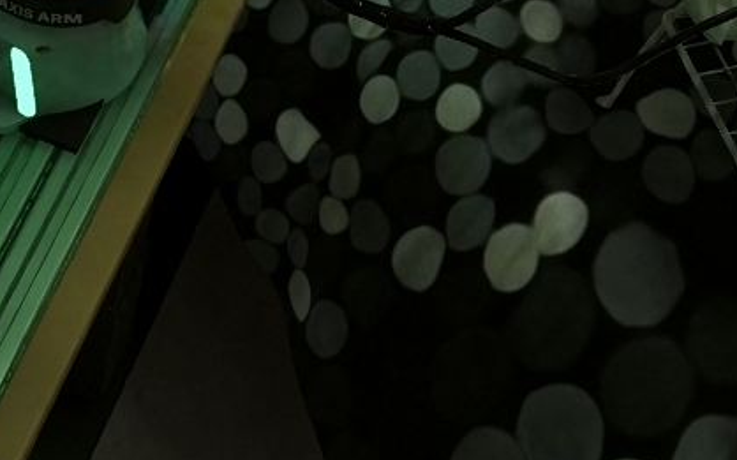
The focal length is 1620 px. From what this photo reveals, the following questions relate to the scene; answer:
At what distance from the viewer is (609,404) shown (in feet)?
4.277

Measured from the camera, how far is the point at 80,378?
1759 mm

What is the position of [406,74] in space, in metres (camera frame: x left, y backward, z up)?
(-0.033, -1.410, 0.135)

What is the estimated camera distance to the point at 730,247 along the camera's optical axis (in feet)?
4.476

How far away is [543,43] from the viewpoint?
1.402m

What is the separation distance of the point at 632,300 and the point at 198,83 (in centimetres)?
39.3

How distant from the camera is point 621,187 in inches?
53.44

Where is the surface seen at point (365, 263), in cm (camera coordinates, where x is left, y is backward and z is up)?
(0.2, -141.8, -2.9)

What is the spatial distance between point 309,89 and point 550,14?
0.228 metres

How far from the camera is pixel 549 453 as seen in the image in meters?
1.328

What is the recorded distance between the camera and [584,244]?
52.87 inches

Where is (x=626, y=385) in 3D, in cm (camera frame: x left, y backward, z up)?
(-20.8, -130.5, -12.5)

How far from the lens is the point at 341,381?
143.0 centimetres

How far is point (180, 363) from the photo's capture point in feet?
6.722
